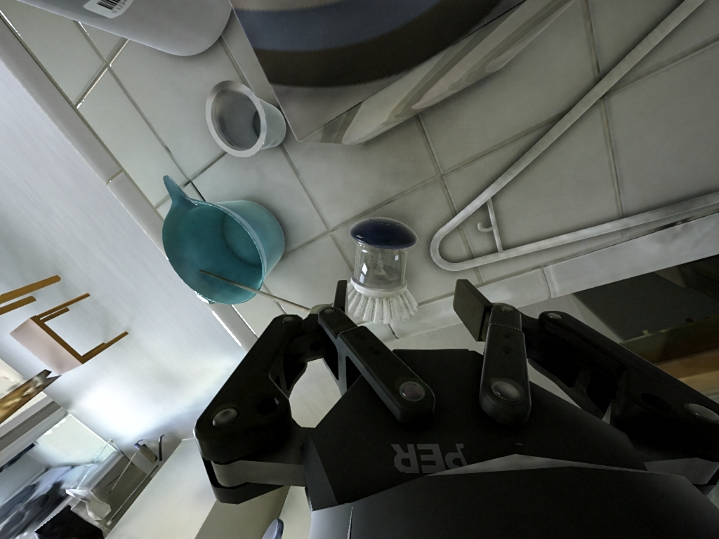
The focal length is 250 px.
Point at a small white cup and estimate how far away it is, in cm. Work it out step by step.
Location: (227, 114)
Edge pixels: (222, 148), (259, 98)
Span in the image = √((259 - 222)² + (148 - 98)²) = 62 px
Actual span ≈ 4.6 cm
Distance = focal length × actual span / span in the image = 250 × 4.6 / 62 = 18.5 cm
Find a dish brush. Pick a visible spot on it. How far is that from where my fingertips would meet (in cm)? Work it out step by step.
Where the fingertips would meet: at (400, 288), depth ≈ 16.8 cm
Dish brush: at (372, 275), depth ≈ 20.0 cm
Forward = object depth - fingertip depth = 20.0 - 16.8 = 3.2 cm
Right of the fingertips ≈ -1.7 cm
Down from the fingertips ≈ -0.8 cm
Straight-line distance = √(forward² + right² + down²) = √(3.2² + (-1.7)² + (-0.8)²) = 3.7 cm
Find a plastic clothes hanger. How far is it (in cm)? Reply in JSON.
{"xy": [653, 215], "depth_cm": 18.4}
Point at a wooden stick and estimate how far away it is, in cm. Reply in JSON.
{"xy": [304, 308], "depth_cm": 19.7}
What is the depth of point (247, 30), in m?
0.081
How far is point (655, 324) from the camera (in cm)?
47.6
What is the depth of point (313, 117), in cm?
8.8
